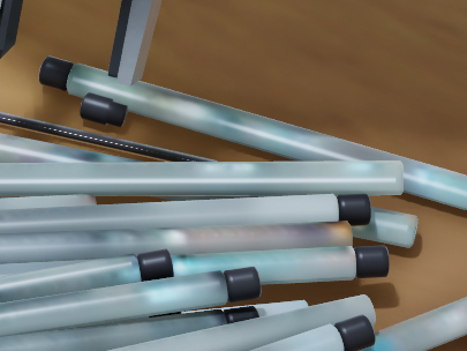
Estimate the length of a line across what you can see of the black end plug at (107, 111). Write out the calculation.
Real size ≈ 1.4 cm
Endpoints: (80, 103), (126, 117)
Apparent size = sqrt((126 - 80)^2 + (117 - 103)^2) = 48 px
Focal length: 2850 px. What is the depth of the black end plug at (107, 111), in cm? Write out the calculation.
Depth = focal length * real size / apparent size = 2850 * 1.4 / 48 = 83.1 cm
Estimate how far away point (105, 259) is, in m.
0.764
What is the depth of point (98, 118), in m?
0.824
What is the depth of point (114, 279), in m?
0.761
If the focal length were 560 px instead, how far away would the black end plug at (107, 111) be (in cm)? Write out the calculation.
Depth = focal length * real size / apparent size = 560 * 1.4 / 48 = 16.3 cm
